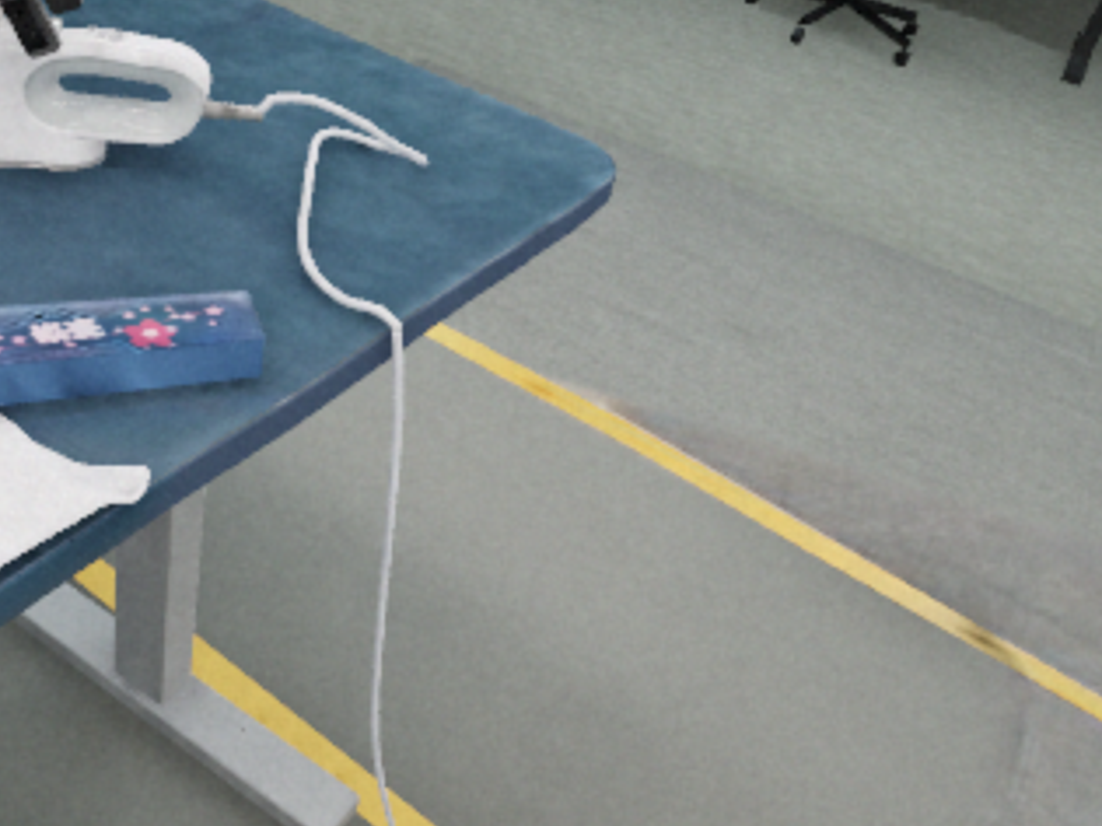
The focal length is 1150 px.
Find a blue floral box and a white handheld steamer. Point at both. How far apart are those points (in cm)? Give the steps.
Blue floral box: at (85, 362), depth ≈ 58.0 cm
White handheld steamer: at (8, 96), depth ≈ 74.3 cm
Difference across the image ≈ 19.8 cm
Depth difference = 74.3 - 58.0 = 16.3 cm
Straight-line distance = √(difference across the image² + depth difference²) = √(19.8² + 16.3²) = 25.6 cm
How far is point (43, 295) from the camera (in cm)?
65.7
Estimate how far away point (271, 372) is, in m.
0.638
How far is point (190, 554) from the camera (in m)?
1.235
